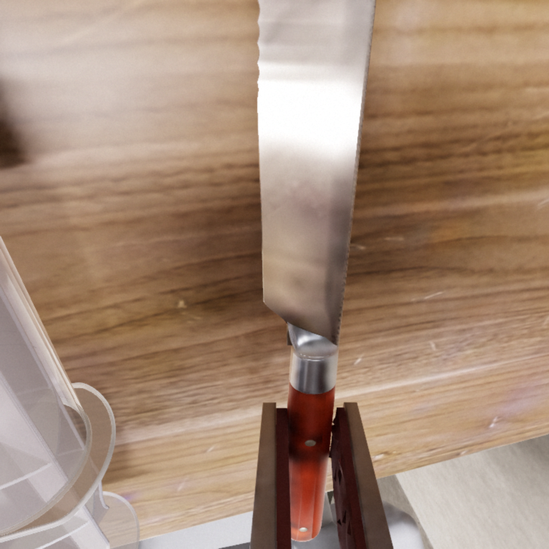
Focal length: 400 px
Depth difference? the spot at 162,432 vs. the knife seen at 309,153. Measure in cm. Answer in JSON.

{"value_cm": 12.2}

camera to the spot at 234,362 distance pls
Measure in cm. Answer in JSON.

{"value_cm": 17.1}

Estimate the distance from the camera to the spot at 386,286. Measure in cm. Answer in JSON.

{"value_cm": 16.7}

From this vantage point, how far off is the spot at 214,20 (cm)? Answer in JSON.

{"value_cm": 9.6}

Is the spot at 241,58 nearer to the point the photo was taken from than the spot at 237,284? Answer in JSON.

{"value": true}

